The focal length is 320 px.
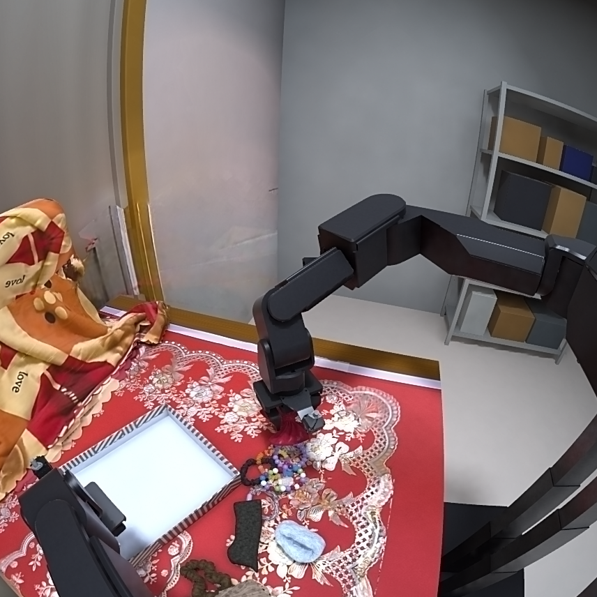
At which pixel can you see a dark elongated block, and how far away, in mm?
(244, 524), 415 mm

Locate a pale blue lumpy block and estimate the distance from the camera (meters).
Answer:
[298,546], 0.385 meters

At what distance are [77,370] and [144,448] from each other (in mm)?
304

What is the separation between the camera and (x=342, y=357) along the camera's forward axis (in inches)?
32.16

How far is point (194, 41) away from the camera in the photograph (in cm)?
102.4

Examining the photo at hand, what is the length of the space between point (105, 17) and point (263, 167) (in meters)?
1.486

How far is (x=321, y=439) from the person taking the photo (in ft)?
1.951

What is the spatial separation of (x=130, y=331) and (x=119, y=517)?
2.022 ft

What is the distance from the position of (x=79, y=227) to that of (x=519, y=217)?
225.4 centimetres

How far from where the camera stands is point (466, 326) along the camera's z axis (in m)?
2.071

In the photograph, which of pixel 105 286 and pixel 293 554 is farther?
pixel 105 286

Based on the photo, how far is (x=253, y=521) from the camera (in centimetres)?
42.0

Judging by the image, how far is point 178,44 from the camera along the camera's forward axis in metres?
0.951

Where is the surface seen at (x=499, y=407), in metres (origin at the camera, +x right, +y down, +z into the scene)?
(1.215, 0.656, 1.611)

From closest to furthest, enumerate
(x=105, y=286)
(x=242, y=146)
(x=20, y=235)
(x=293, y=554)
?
(x=293, y=554) < (x=20, y=235) < (x=105, y=286) < (x=242, y=146)

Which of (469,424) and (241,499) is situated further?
(469,424)

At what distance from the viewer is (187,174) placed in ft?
4.229

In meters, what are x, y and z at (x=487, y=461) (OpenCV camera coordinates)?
(0.967, 0.829, 1.299)

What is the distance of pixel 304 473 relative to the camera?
51.8 cm
